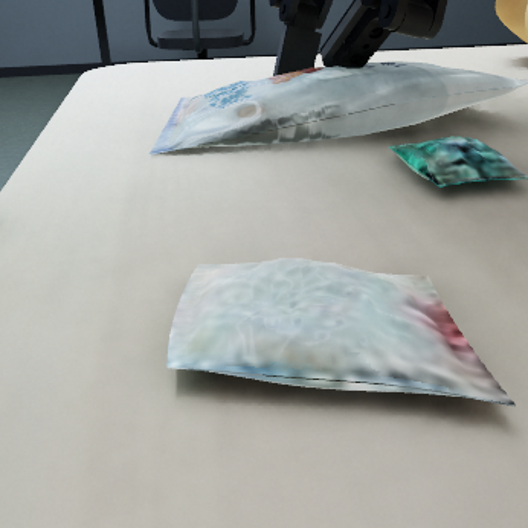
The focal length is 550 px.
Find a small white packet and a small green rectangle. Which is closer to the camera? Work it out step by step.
Small white packet: at (275, 315), depth ~ 11.8 cm
Small green rectangle: at (453, 170), depth ~ 20.8 cm
Depths: 11.8 < 20.8
Closer to the camera: small white packet
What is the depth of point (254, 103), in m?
0.265
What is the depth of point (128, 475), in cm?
9.8
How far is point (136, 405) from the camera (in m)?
0.113
